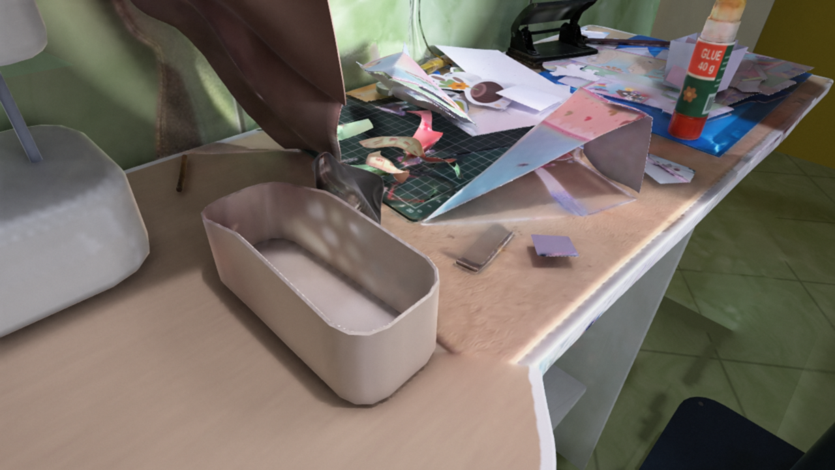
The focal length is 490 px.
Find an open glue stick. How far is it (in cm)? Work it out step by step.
Position in the image: (714, 44)
Opposite edges: (690, 61), (723, 73)
Apparent span = sqrt((723 - 690)^2 + (73 - 61)^2) = 35 px
Physical span: about 3.0 cm
Distance from the camera = focal length * physical span / apparent span = 490 * 3.0 / 35 = 42.0 cm
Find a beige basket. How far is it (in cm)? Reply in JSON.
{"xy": [312, 251], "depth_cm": 31.8}
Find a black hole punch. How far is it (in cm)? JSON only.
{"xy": [566, 48], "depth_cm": 67.2}
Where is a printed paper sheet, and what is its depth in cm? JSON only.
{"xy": [622, 89], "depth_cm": 56.7}
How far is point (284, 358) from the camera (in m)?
0.256
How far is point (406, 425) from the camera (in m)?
0.227
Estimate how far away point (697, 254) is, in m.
2.022
